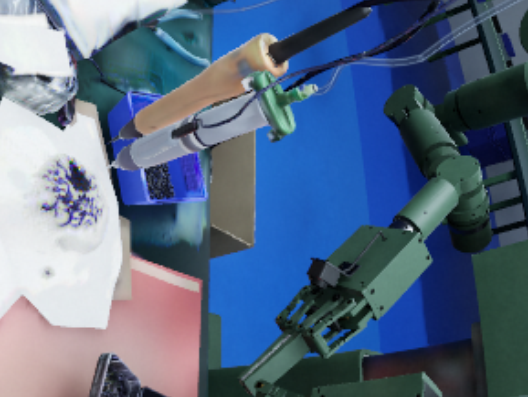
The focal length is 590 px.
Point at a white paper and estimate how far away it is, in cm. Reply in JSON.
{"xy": [42, 178], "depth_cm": 48.9}
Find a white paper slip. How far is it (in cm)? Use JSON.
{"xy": [21, 52], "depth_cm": 48.2}
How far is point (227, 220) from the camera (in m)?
1.438
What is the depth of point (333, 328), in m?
0.568
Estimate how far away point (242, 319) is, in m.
1.915
